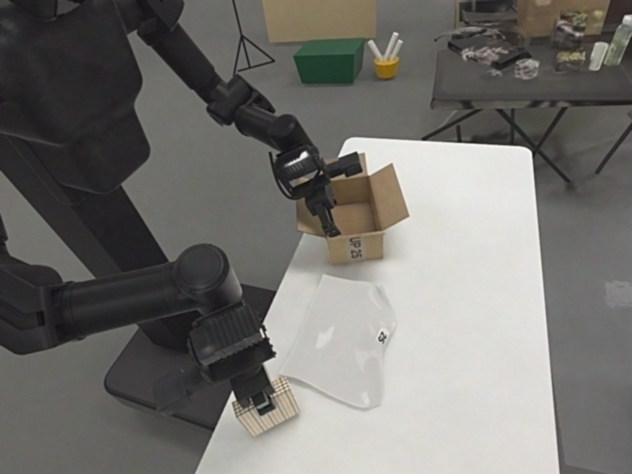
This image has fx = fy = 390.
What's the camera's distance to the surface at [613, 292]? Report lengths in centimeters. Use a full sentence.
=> The image puts the surface at [613, 292] at a depth of 167.4 centimeters.
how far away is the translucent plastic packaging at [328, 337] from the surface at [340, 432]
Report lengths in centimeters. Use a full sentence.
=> The distance separating the surface at [340, 432] and the translucent plastic packaging at [328, 337] is roughly 19.4 centimeters.
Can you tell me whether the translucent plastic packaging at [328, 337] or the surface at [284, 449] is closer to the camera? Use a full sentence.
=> Of the translucent plastic packaging at [328, 337] and the surface at [284, 449], the one in front from the camera's view is the surface at [284, 449].
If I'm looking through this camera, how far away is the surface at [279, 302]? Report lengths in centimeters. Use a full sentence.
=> Along the camera's viewing axis, the surface at [279, 302] is 93.1 centimeters out.
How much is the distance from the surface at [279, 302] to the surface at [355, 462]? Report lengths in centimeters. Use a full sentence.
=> The vector from the surface at [279, 302] to the surface at [355, 462] has a length of 38.1 centimeters.
